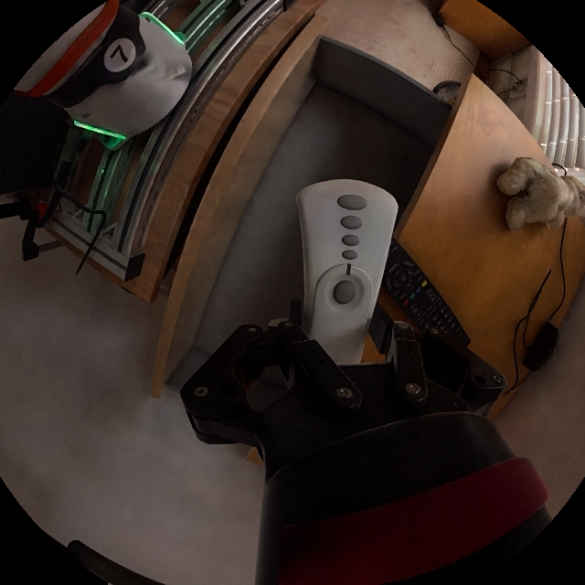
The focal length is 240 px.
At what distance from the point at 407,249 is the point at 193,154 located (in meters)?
0.300

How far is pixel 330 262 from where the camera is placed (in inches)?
5.17

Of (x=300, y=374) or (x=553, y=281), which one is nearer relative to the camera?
(x=300, y=374)

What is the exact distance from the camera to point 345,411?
2.62 inches

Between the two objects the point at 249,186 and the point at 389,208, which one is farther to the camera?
the point at 249,186

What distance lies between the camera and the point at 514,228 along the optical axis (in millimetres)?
221

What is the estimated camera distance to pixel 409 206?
0.254m

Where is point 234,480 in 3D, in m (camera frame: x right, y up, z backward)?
(-0.129, -0.418, -0.404)

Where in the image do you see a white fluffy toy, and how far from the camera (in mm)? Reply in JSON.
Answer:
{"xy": [520, 175], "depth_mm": 177}

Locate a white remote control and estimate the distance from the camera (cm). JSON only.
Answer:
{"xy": [339, 271], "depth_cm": 13.0}

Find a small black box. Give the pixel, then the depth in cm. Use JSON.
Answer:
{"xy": [544, 349], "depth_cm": 26.4}

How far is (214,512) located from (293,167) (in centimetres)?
72.0

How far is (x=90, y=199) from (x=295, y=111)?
410mm

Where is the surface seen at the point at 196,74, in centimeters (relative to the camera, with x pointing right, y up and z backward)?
(-12.0, 27.2, -19.1)

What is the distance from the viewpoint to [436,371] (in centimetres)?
11.6

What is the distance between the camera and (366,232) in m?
0.125

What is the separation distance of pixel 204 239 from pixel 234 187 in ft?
0.301

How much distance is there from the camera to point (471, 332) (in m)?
0.293

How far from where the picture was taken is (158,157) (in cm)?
22.9

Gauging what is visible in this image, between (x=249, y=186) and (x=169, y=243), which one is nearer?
(x=169, y=243)
